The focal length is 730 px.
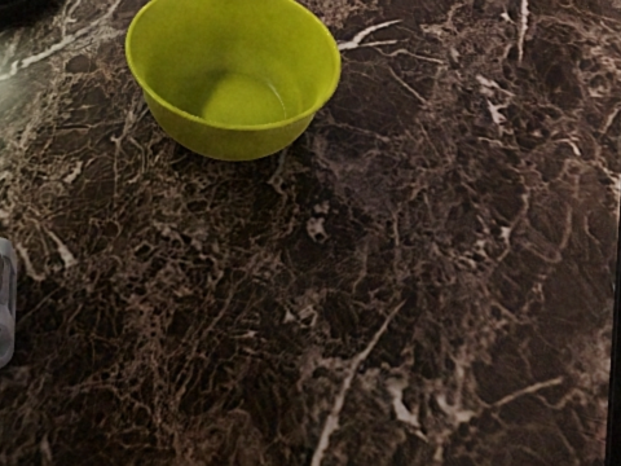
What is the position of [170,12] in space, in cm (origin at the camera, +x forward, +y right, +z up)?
(41.1, -7.8, 12.3)

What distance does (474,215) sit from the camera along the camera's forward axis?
1.383 ft

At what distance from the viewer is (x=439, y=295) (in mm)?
386

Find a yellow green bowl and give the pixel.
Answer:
(293, 67)

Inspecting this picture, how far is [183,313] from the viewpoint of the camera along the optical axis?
355mm

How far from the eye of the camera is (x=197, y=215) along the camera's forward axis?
38.9cm

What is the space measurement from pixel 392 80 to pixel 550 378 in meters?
0.214

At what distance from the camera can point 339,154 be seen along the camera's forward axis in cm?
43.1

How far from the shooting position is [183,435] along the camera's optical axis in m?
0.322

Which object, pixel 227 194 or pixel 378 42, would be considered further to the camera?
pixel 378 42

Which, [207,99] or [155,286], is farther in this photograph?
[207,99]

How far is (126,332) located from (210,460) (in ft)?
0.238

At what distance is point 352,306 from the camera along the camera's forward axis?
37.3 cm

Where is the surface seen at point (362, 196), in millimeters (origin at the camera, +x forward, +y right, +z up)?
(416, 30, 21)

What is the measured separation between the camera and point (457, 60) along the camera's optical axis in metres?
0.498

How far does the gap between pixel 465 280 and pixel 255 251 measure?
4.48 inches

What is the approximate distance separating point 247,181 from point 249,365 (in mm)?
110

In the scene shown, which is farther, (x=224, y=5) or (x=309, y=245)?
(x=224, y=5)
